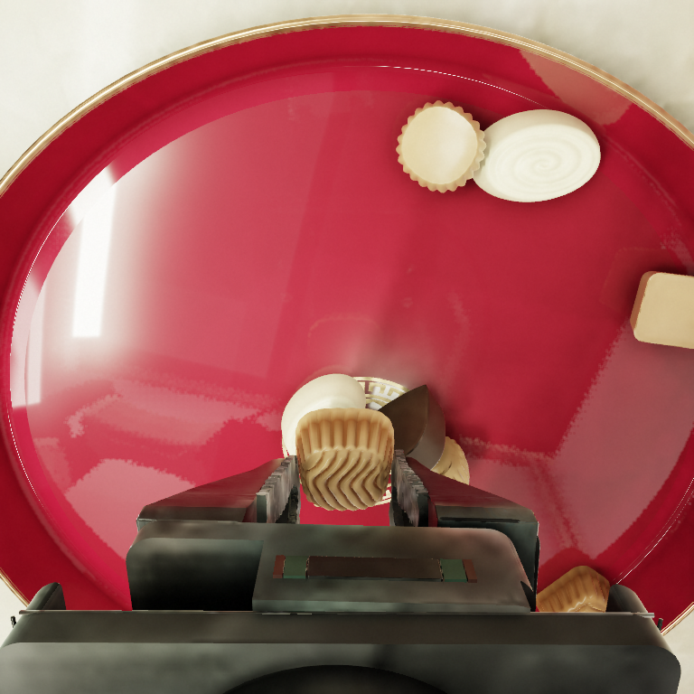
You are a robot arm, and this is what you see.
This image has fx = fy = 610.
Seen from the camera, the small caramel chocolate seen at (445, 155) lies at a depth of 173 millimeters.
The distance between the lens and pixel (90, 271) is 209 millimeters.
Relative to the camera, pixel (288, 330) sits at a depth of 219 millimeters.
